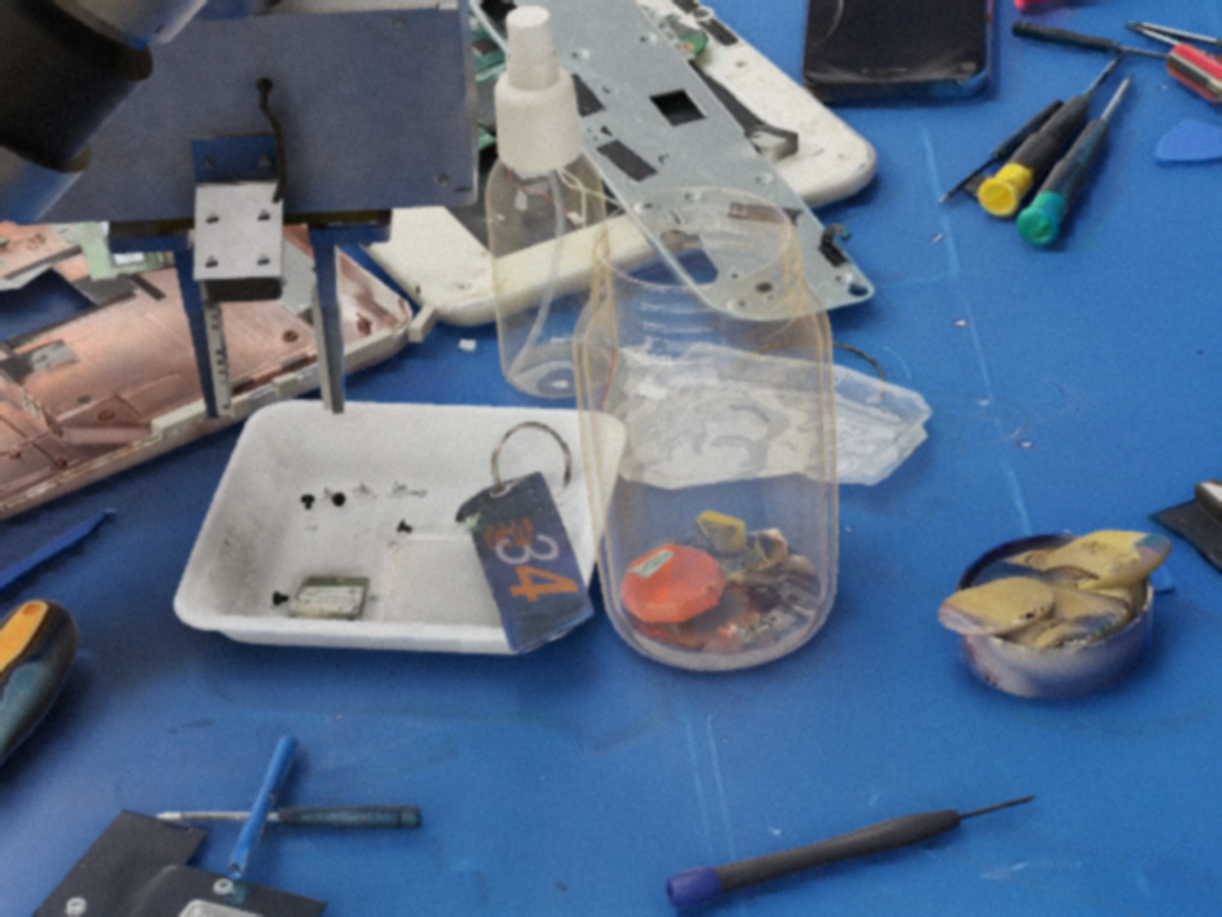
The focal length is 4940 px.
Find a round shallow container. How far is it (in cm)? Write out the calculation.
Location: (1009, 606)
Edges: (949, 628), (1155, 570)
Size in the image = sqrt((1155 - 949)^2 + (628 - 570)^2) = 214 px
Real size ≈ 6.8 cm
Depth = focal length * real size / size in the image = 4940 * 6.8 / 214 = 157.0 cm
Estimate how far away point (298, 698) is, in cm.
155.4
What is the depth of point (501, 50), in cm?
185.4
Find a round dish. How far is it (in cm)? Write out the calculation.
Location: (1093, 671)
Edges: (977, 677), (1151, 625)
Size in the image = sqrt((1151 - 977)^2 + (677 - 625)^2) = 182 px
Real size ≈ 5.6 cm
Depth = focal length * real size / size in the image = 4940 * 5.6 / 182 = 152.0 cm
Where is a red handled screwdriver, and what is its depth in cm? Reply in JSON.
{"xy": [1194, 62], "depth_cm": 182.3}
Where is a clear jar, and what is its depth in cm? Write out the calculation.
Location: (697, 484)
Edges: (692, 187), (721, 670)
Size in the image = sqrt((721 - 692)^2 + (670 - 187)^2) = 484 px
Real size ≈ 15.0 cm
Depth = focal length * real size / size in the image = 4940 * 15.0 / 484 = 153.1 cm
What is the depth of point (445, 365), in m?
1.710
